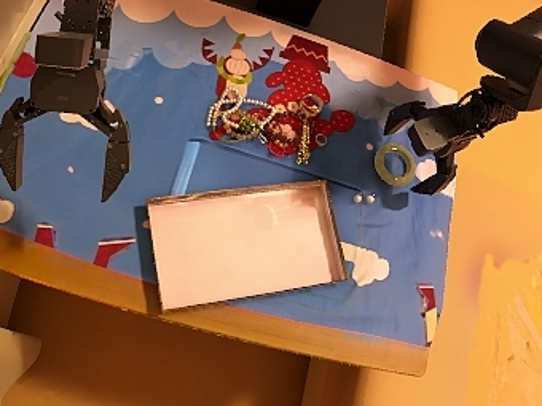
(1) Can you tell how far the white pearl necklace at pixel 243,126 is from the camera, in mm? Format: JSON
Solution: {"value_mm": 843}
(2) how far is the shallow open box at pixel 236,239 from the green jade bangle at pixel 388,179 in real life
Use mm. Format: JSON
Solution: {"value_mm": 297}
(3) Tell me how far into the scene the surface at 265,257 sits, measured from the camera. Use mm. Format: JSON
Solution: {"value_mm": 812}
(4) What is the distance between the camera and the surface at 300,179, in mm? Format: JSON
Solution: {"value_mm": 869}
